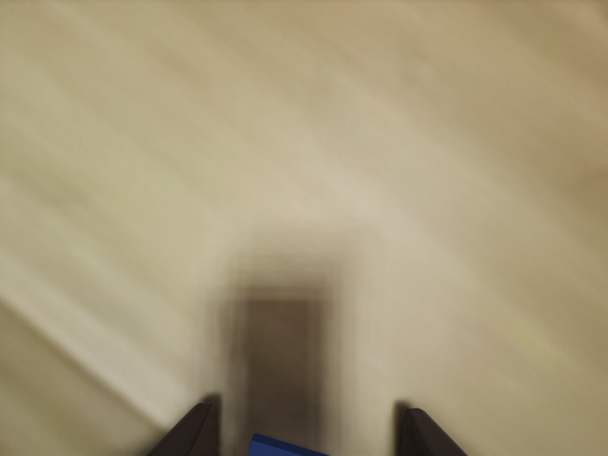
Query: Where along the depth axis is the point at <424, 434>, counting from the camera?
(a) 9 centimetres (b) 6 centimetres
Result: a
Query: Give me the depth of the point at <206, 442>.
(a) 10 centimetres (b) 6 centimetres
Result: a
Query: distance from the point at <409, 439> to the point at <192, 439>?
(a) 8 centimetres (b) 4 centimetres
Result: b
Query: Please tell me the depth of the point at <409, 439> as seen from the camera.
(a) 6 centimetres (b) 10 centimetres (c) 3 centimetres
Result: b
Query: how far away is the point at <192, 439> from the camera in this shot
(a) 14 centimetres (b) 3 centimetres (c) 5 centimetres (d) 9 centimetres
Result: d
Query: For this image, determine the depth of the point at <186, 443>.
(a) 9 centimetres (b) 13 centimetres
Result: a
